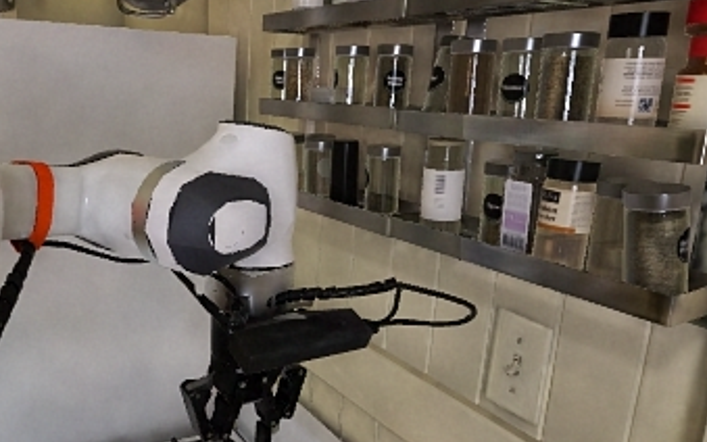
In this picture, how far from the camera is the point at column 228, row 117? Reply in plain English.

In camera coordinates, the point at column 228, row 117 has a depth of 107.6 cm.

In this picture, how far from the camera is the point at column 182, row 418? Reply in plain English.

In camera coordinates, the point at column 182, row 418 has a depth of 114.9 cm.

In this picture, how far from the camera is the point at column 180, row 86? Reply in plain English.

In camera coordinates, the point at column 180, row 86 has a depth of 100.5 cm.

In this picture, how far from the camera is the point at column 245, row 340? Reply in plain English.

In camera coordinates, the point at column 245, row 340 has a depth of 51.6 cm.

